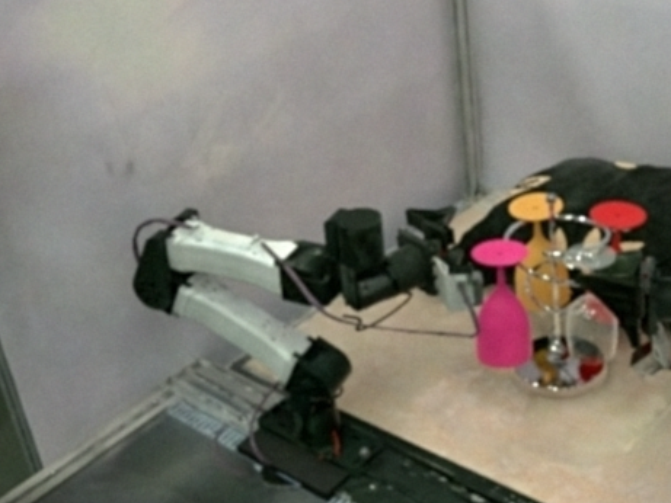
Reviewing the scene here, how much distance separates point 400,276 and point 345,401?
1.147 ft

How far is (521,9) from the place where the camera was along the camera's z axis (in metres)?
1.974

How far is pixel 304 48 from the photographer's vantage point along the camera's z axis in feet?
5.890

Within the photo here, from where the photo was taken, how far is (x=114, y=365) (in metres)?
1.688

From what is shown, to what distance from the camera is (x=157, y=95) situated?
63.05 inches

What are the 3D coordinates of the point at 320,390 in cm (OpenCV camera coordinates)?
(-1.9, 18.9, 149.1)

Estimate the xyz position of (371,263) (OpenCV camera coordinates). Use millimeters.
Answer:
(46, 15, 1356)

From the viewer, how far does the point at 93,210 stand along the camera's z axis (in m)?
1.577

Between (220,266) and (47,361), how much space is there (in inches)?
12.36

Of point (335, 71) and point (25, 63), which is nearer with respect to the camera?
point (25, 63)

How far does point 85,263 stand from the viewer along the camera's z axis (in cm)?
159.2

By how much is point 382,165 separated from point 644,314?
0.709 metres

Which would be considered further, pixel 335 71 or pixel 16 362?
pixel 335 71

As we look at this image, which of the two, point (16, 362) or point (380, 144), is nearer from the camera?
point (16, 362)

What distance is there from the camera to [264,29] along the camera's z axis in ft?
5.634

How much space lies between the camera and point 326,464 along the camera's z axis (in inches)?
60.36

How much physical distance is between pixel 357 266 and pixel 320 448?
12.92 inches
